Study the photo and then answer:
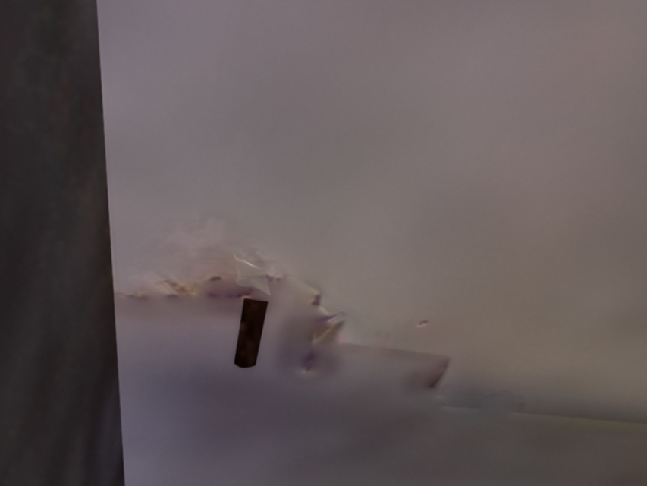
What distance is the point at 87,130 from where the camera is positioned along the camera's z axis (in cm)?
62.7

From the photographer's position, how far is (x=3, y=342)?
483 millimetres

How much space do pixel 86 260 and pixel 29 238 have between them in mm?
187

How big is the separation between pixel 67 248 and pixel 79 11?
199mm

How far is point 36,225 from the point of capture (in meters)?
0.52

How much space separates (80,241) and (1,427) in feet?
0.67

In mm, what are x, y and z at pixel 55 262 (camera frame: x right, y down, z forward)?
(-221, 16, 584)

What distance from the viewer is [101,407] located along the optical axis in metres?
0.89

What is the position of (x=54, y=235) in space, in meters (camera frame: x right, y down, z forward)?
(-0.217, -0.006, 0.571)

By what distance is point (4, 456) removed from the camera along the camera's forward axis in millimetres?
522

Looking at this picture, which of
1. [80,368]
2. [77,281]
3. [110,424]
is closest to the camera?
[77,281]

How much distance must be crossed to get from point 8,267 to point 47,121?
11.1 cm

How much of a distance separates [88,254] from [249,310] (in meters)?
0.23

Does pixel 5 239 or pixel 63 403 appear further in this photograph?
pixel 63 403

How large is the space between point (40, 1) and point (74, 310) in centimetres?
31.1

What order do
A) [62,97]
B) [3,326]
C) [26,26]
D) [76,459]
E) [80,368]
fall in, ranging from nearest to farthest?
[26,26] → [3,326] → [62,97] → [80,368] → [76,459]

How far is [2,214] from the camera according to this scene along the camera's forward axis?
0.45 meters

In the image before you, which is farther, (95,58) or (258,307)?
(258,307)

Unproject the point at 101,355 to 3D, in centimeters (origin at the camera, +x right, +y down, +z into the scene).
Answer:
(-26.3, 13.3, 83.8)

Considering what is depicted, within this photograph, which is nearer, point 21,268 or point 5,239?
point 5,239

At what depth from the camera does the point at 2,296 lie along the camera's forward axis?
0.47m

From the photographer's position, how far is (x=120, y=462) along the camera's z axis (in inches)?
44.07

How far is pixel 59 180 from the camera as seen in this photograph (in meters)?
0.56
